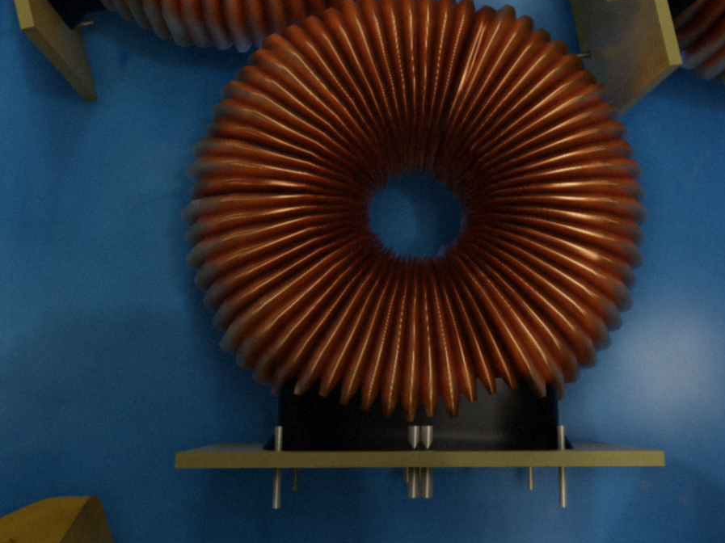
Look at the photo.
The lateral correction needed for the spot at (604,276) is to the right.
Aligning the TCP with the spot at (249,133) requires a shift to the left.
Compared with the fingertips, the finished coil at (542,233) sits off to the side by 0.9 cm to the right.
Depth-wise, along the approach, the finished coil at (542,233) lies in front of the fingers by 2.2 cm.
